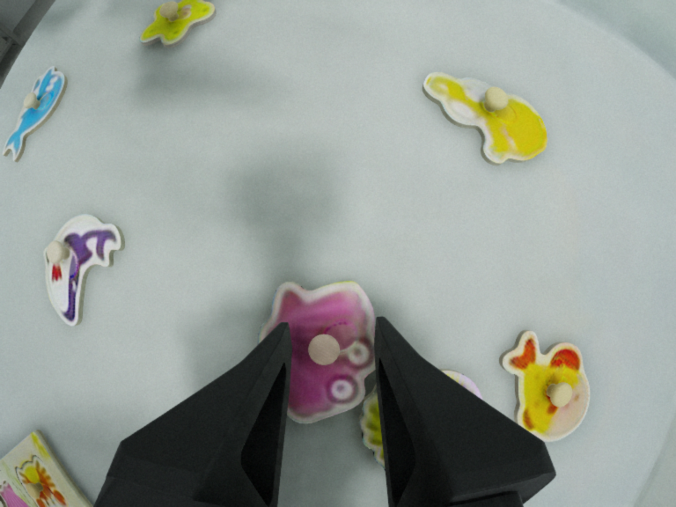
With respect to the gripper, is the spot at (526, 187) located on the left or on the right?
right
How much more must the gripper move forward for its fingers to be level with the spot at (426, 22)?
approximately 10.7 cm
Work out how far the gripper fingertips are from the spot at (667, 133).
approximately 27.8 cm
wrist cam says up or down from the gripper axis for the spot at (426, 22)?
up
How far do I shift left or right to line up with the spot at (426, 22)?
right by 5.2 cm
Forward distance along the gripper's axis, fingertips to the spot at (526, 187)?
approximately 5.0 cm
